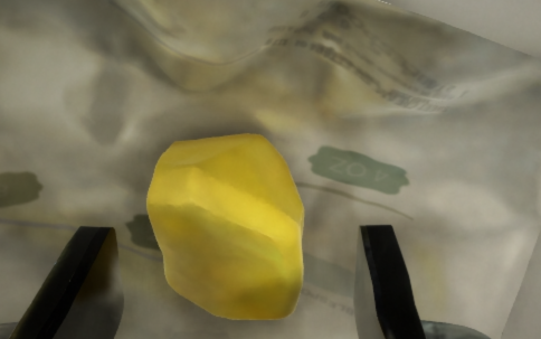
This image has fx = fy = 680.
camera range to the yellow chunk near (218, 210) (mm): 125
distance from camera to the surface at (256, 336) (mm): 175
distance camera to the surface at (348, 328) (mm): 175
